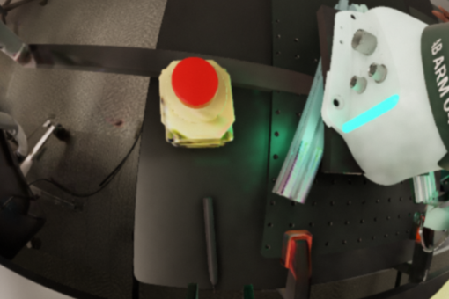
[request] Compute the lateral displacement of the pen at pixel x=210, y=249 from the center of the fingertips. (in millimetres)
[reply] 12 millimetres left
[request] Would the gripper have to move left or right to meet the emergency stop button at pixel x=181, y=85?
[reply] left
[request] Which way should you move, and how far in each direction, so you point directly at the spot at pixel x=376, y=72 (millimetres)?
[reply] 128 millimetres right, 166 millimetres up
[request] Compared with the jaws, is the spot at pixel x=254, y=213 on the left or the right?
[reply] right
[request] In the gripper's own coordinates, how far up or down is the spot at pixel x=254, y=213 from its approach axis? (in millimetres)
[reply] 31 millimetres up
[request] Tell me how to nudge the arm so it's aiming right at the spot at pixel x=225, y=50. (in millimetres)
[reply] 4 millimetres right, 223 millimetres up
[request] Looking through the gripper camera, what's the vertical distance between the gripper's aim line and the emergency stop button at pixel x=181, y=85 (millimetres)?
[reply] 152 millimetres up
